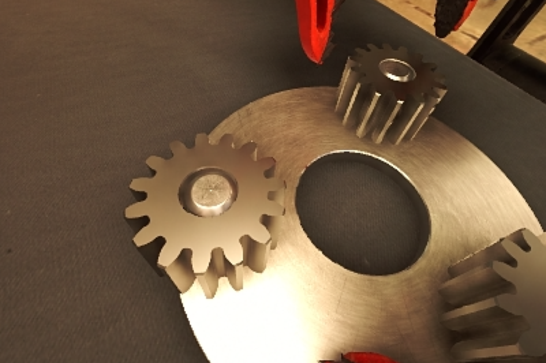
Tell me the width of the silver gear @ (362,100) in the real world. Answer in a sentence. The silver gear @ (362,100) has a width of 4.2cm.
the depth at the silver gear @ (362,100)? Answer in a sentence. The distance from the camera to the silver gear @ (362,100) is 12.0cm.
